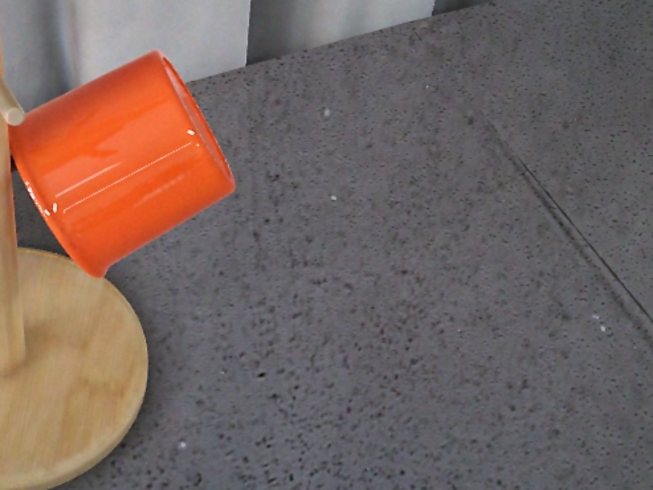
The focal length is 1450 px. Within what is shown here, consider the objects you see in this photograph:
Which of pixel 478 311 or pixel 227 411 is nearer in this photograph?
pixel 227 411

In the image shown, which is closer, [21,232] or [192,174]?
[192,174]

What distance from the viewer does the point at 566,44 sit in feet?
2.767

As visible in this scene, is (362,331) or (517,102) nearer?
(362,331)

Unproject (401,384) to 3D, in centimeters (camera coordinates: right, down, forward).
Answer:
(3.5, 6.5, 67.8)

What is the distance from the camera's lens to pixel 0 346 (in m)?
0.625

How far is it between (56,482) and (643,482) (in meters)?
0.263

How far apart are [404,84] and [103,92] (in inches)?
11.32

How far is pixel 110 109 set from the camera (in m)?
0.546

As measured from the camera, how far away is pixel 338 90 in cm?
79.8

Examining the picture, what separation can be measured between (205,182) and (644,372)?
260 mm

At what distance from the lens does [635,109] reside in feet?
2.674

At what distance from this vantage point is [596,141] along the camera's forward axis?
0.796m

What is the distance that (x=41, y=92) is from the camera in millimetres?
815

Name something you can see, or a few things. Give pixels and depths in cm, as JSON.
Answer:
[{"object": "orange cup", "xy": [159, 143], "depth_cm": 54.3}]

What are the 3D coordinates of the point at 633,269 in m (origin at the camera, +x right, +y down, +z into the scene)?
(0.156, 0.012, 0.740)

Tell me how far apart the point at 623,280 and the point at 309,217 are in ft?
0.530

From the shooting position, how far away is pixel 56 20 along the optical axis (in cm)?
77.0
